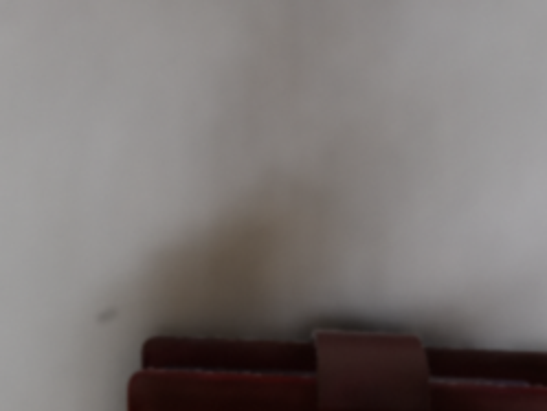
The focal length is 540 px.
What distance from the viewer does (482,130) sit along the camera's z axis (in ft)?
0.407

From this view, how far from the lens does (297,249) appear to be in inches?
5.30

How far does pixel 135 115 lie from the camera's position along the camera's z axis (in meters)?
0.122

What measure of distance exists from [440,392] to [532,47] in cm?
8.0

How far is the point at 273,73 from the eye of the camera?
11.8 centimetres

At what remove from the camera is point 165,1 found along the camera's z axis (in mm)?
112

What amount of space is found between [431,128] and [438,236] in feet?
0.089

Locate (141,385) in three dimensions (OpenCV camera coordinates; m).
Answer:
(-0.030, 0.039, 0.128)

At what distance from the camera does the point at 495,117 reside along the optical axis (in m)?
0.123

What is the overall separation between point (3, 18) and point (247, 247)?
0.077 meters

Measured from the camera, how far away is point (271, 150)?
12.5 centimetres

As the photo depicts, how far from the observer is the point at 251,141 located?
0.124 metres

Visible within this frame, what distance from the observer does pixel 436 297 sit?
140 mm

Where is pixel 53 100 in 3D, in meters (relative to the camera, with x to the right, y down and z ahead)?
(-0.050, -0.025, 0.120)

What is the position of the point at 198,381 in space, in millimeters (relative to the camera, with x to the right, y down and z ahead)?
(-17, 38, 128)

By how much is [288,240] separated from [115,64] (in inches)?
2.30

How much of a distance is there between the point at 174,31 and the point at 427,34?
0.056 meters
